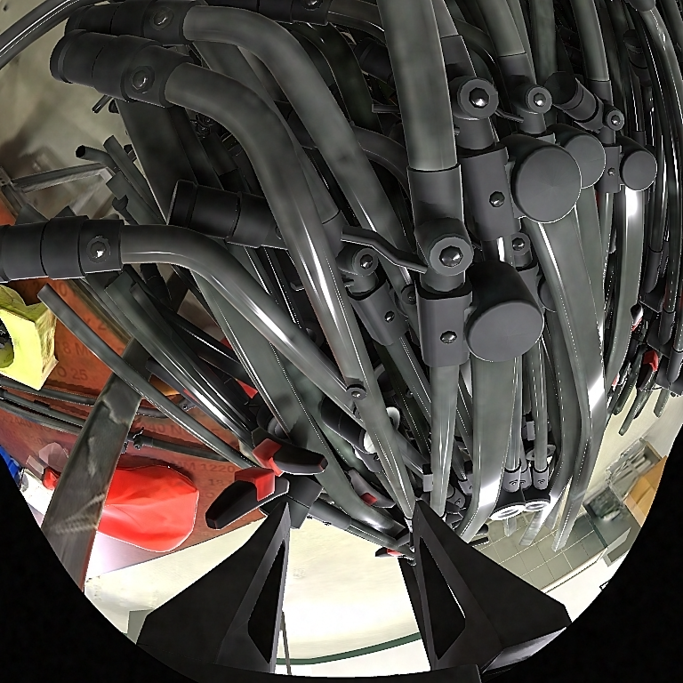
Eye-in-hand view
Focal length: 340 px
<question>How far off is the surface at <309, 496> from whoever took this picture? Answer in a sentence.</question>
<answer>The distance between the lens and the surface at <309, 496> is 327 millimetres.</answer>
<question>Please tell me the depth of the surface at <186, 373> as seen from the camera. Answer in a sentence.</question>
<answer>Measured from the camera, the surface at <186, 373> is 303 millimetres away.</answer>
<question>What's the camera's distance to the surface at <259, 132>? Answer in a sentence.</question>
<answer>Relative to the camera, the surface at <259, 132> sits at a depth of 105 millimetres.</answer>
<question>I'm wondering how far the surface at <431, 607> is from the surface at <259, 132>. Answer in a sentence.</question>
<answer>The estimated distance from the surface at <431, 607> to the surface at <259, 132> is 181 millimetres.</answer>
<question>Tell me the distance from the camera to the surface at <214, 490>. Answer in a sentence.</question>
<answer>Looking through the camera, the surface at <214, 490> is about 742 millimetres away.</answer>
<question>how far away is the surface at <615, 392> from the surface at <186, 373>
Answer in a sentence.</question>
<answer>The surface at <186, 373> and the surface at <615, 392> sit about 837 millimetres from each other.</answer>
<question>Which has more distance from the camera: the surface at <142, 473> or the surface at <431, 607>? Answer in a sentence.</question>
<answer>Of the pair the surface at <431, 607> and the surface at <142, 473>, the one farther out is the surface at <142, 473>.</answer>
<question>Depth of the surface at <615, 392> from the viewer? Answer in a sentence.</question>
<answer>The surface at <615, 392> lies at roughly 589 millimetres from the camera.</answer>
